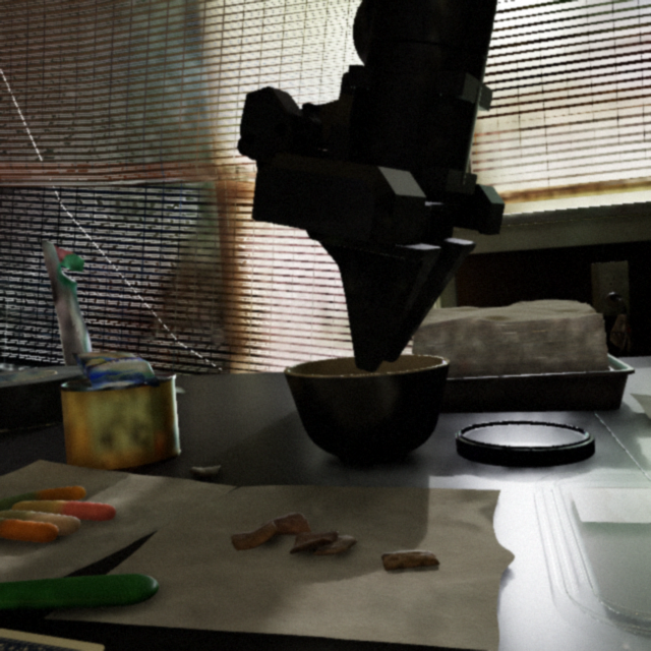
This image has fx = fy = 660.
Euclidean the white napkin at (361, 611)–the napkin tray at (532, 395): 15 inches
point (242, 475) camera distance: 17 inches
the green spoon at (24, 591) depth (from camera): 10 inches
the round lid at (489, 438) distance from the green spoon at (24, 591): 12 inches
